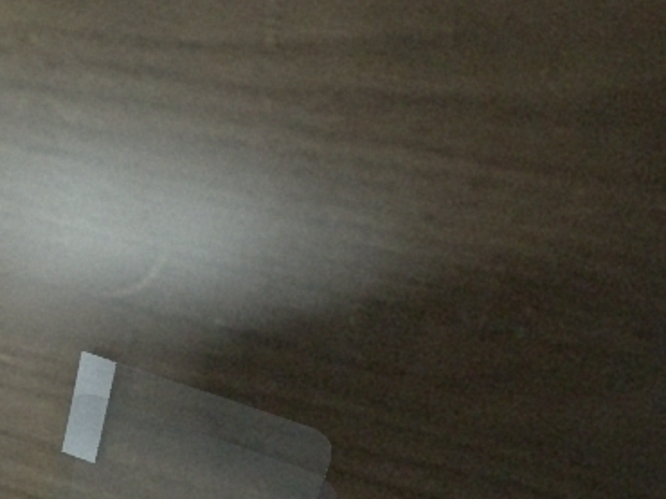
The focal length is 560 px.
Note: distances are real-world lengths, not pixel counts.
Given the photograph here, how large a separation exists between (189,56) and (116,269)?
0.049 meters

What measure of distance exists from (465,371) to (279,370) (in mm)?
40

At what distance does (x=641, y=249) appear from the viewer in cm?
11.8

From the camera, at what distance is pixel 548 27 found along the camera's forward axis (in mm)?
111

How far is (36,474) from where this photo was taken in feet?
0.439

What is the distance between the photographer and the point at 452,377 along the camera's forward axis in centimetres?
12.4

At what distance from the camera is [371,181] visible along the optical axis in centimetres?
11.7

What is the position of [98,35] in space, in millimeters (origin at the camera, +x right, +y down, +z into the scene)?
(-49, -45, 112)

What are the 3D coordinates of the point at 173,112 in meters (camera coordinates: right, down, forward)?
(-0.034, -0.029, 0.115)

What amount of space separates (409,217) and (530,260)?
25 millimetres

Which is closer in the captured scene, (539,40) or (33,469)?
(539,40)

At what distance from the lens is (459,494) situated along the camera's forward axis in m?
0.129

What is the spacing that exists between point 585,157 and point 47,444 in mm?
138

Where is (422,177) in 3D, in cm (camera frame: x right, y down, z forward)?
(1.7, -1.4, 11.6)

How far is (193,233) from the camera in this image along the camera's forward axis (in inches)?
4.72

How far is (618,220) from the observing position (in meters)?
0.117

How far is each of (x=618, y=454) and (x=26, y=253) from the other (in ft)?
0.451

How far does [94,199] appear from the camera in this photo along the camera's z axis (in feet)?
0.391
